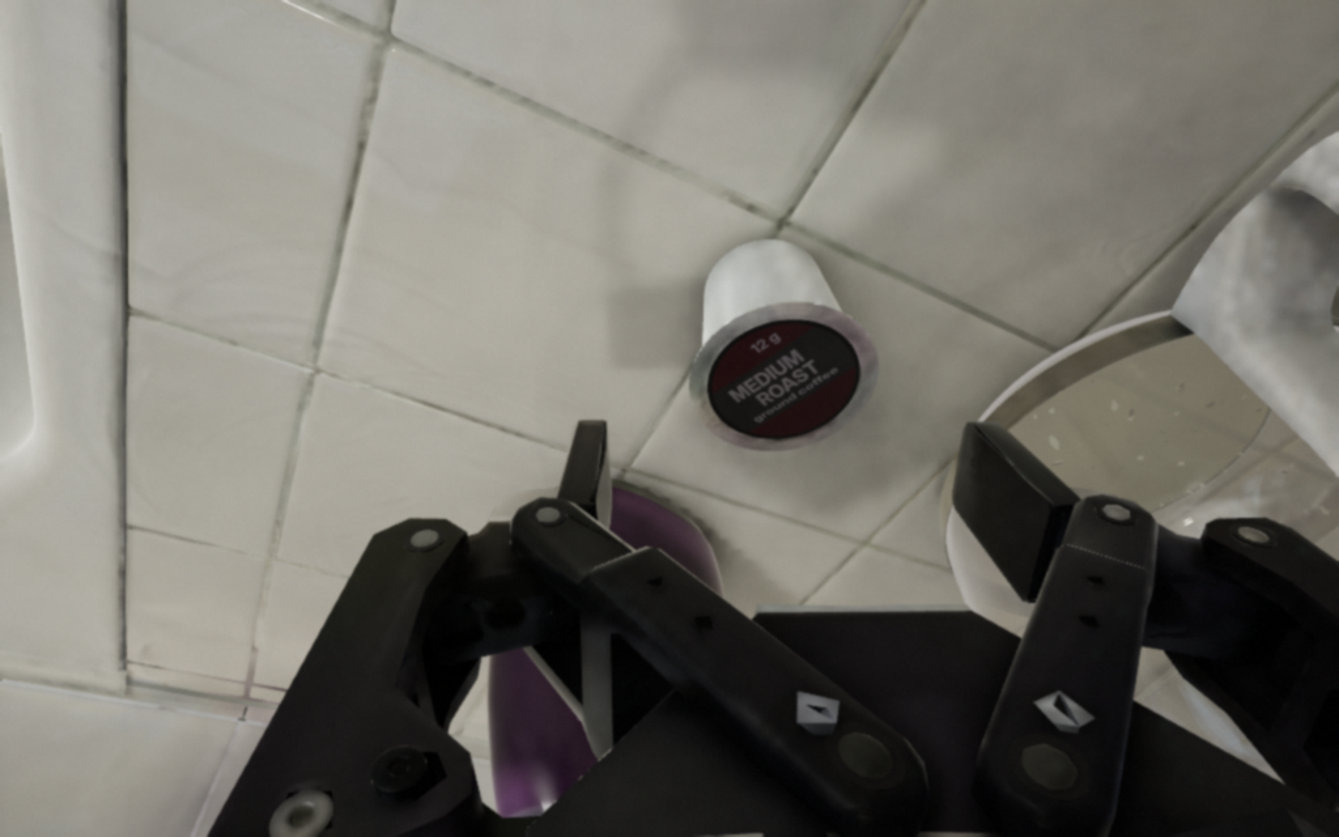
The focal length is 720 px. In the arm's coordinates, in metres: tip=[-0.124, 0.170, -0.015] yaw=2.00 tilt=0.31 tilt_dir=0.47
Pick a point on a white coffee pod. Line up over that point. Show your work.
White coffee pod: at (760, 334)
Going straight down, the gripper lands at: (764, 383)
Gap right in the picture ≈ -0.003 m
Gap up in the picture ≈ 0.016 m
Picture right, in the arm's axes = (cos(yaw), sin(yaw)) = (cos(2.00), sin(2.00)) = (-0.416, 0.909)
Picture up, in the arm's axes = (-sin(yaw), cos(yaw)) = (-0.909, -0.416)
Move = gap right * picture right + gap up * picture up = -0.003 * (-0.416, 0.909) + 0.016 * (-0.909, -0.416) = (-0.013, -0.009) m
Target = tip + move = (-0.124, 0.170) + (-0.013, -0.009) = (-0.137, 0.161) m
Distance to move = sqrt((-0.013)^2 + (-0.009)^2) = 0.016 m
Already lined up (within 0.02 m)? 0.016 < 0.02, so yes
